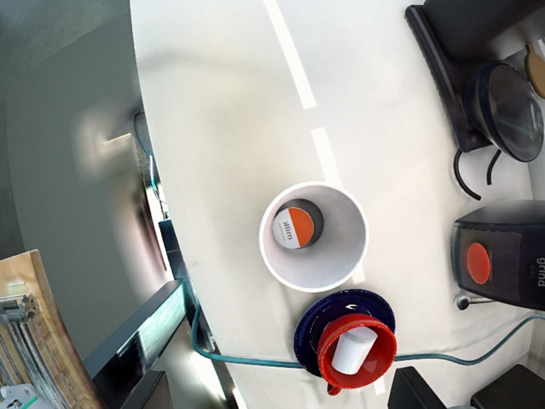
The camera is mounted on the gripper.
sideways move needed to align with the coffee grinder seen at (531, 257)? Report lengths in inches.
Answer:
11.0 inches to the right
left/right distance from the fingertips to the spot at pixel (404, 88)
Report lengths in inches.
Answer:
6.9 inches to the right
With respect to the gripper, is the smoky transparent container located on the left or on the right?
Answer:
Right
